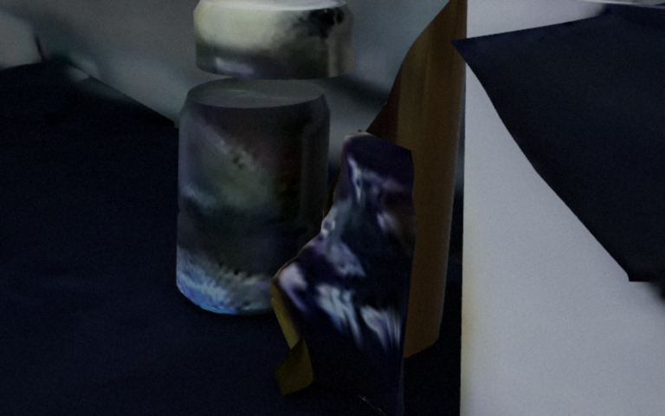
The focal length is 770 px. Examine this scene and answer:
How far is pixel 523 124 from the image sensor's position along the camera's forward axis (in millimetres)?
222

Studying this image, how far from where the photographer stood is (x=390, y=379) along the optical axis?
32.1 centimetres

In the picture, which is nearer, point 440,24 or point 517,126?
point 517,126

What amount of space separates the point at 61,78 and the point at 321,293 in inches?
21.27

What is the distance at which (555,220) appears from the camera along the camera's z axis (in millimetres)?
255

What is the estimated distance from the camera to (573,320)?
26.2 cm

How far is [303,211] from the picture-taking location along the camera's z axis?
0.389 m

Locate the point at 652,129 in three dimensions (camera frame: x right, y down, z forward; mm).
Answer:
(87, -21, 210)

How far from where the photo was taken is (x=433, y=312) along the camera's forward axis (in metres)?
0.373

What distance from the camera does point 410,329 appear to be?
0.365 meters

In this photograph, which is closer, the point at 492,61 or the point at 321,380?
the point at 492,61

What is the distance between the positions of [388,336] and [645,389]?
97mm

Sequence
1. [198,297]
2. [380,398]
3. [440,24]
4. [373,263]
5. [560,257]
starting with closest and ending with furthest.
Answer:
[560,257] → [373,263] → [440,24] → [380,398] → [198,297]

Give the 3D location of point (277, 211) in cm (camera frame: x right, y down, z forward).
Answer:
(-2.7, 0.2, 38.1)

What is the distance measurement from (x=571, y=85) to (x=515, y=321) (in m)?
0.092

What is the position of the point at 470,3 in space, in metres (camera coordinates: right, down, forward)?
(0.044, -0.066, 0.247)

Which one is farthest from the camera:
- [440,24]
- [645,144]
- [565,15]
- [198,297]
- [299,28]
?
[198,297]

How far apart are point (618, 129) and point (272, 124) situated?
18.6 cm

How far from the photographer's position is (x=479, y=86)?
0.834 feet

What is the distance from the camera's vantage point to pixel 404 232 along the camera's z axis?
0.278 m

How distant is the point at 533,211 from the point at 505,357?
0.192 feet

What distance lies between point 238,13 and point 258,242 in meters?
0.111

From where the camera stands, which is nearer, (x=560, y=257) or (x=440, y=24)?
(x=560, y=257)
